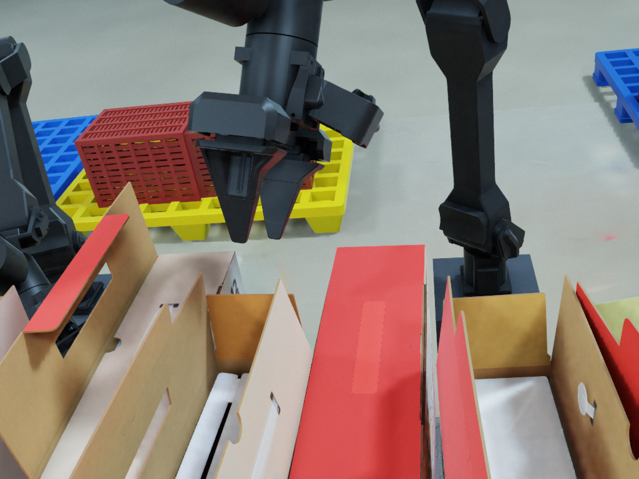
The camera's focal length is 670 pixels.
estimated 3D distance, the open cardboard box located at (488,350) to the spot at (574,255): 184 centimetres.
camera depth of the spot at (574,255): 219 centimetres.
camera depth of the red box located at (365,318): 56 centimetres.
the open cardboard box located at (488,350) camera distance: 49 centimetres.
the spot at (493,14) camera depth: 66 centimetres.
